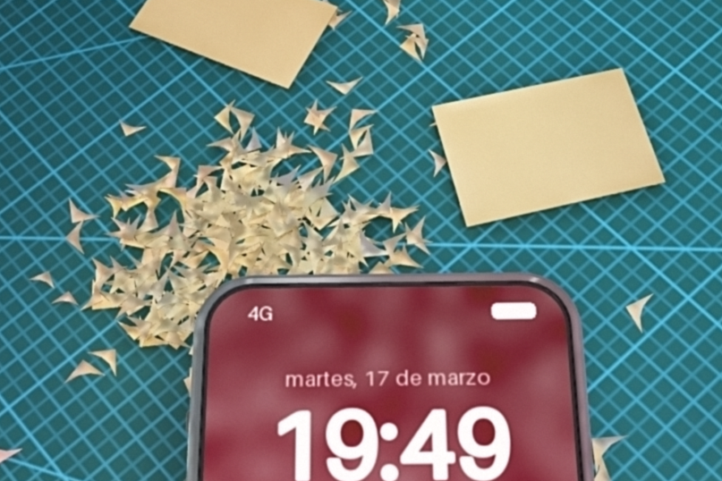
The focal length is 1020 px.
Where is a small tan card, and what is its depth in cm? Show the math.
Location: (590, 161)
Opposite edges: (449, 166), (643, 123)
Apparent span = sqrt((643 - 449)**2 + (166 - 123)**2) = 199 px
Physical span ~ 5.6 cm
Depth = focal length * physical span / apparent span = 1020 * 5.6 / 199 = 28.7 cm
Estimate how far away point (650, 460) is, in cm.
25.5
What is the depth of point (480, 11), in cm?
30.7
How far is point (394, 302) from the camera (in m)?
0.19
